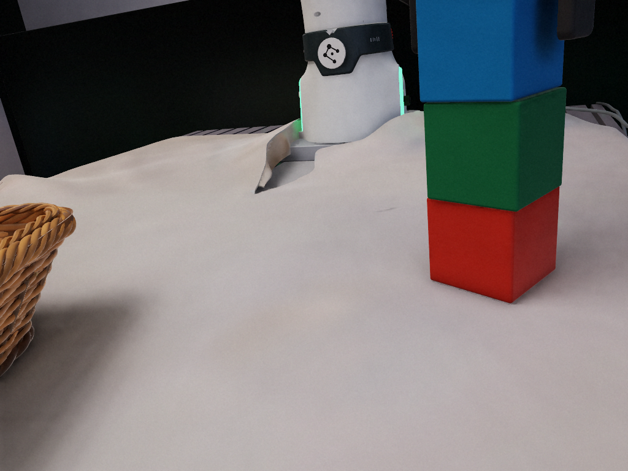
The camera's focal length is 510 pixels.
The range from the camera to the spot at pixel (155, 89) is 1166 millimetres.
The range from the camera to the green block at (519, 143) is 222 millimetres.
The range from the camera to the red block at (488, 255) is 252 millimetres.
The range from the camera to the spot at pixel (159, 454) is 183 millimetres.
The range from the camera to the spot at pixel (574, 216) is 354 millimetres.
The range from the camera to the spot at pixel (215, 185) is 556 millimetres.
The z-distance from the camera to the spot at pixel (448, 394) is 195 millimetres.
